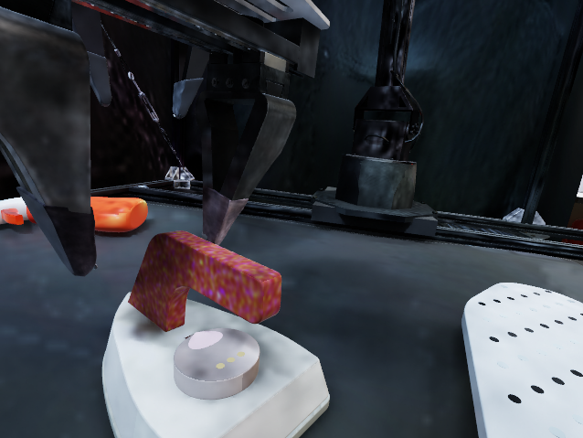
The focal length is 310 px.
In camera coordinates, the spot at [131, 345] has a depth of 140 mm.
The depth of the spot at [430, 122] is 645 mm.
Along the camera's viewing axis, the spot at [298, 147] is 713 mm out.
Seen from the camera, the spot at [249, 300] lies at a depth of 106 mm.
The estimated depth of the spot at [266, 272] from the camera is 107 mm.
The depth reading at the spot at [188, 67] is 225 mm.
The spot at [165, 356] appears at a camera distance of 135 mm.
